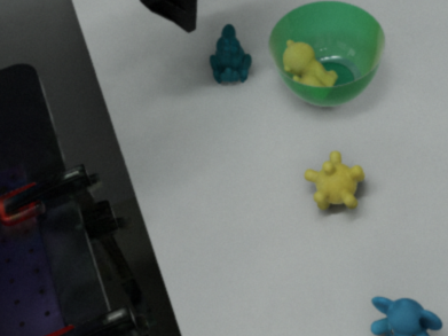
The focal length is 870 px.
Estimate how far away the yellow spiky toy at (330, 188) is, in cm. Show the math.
Physical size ≈ 6.7 cm
Endpoints: (314, 200), (360, 167)
Apparent size = sqrt((360 - 314)^2 + (200 - 167)^2) = 57 px
Depth = focal length * physical size / apparent size = 870 * 6.7 / 57 = 102.3 cm
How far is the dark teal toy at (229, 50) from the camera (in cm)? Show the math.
Physical size ≈ 7.9 cm
Endpoints: (229, 24), (231, 82)
Apparent size = sqrt((231 - 229)^2 + (82 - 24)^2) = 58 px
Depth = focal length * physical size / apparent size = 870 * 7.9 / 58 = 118.5 cm
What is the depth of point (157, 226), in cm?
106.9
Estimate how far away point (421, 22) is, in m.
1.264
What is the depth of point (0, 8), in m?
1.445
